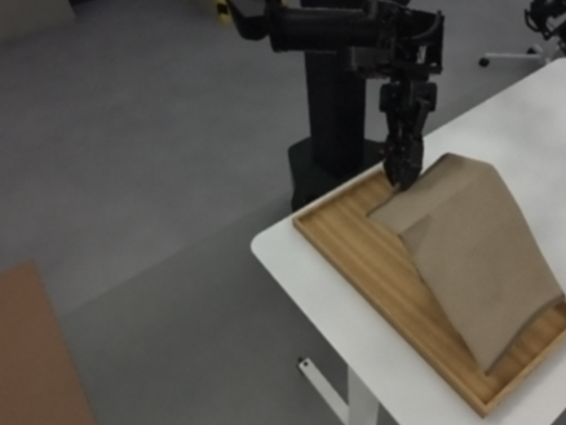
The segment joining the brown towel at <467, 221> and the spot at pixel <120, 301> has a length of 1.54 metres.
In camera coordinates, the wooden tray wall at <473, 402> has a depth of 0.62 metres.
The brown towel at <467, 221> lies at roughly 0.64 metres from the camera.
